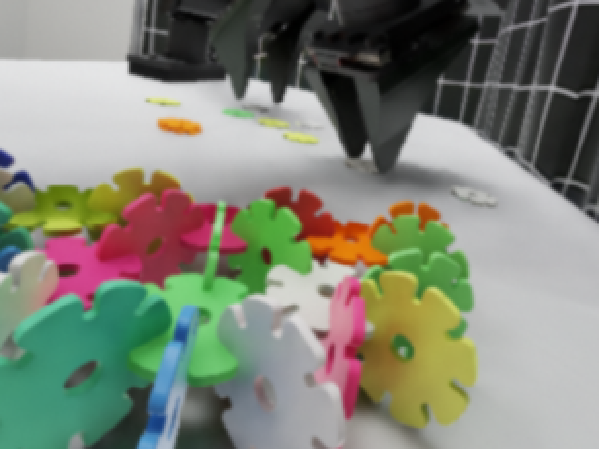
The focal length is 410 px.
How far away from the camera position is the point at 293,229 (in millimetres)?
112

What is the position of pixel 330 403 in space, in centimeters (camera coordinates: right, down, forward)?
(0.5, 2.4, 6.8)

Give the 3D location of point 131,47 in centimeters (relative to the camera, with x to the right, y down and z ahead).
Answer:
(-37.1, -40.5, 85.6)

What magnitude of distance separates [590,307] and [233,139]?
241 millimetres

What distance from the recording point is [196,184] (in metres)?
0.21

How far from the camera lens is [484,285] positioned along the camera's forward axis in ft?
0.54

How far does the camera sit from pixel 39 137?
235 millimetres

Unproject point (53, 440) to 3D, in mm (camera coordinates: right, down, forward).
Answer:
(-39, 32, 77)

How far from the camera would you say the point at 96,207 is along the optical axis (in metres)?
0.13

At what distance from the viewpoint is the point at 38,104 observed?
0.992 feet

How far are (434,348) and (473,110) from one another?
0.75 metres

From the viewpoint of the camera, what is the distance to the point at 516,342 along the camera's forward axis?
0.14 m

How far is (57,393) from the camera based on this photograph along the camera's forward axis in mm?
73

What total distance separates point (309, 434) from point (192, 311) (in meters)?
0.03

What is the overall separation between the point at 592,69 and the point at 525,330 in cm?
31.2

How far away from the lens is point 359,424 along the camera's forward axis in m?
0.10
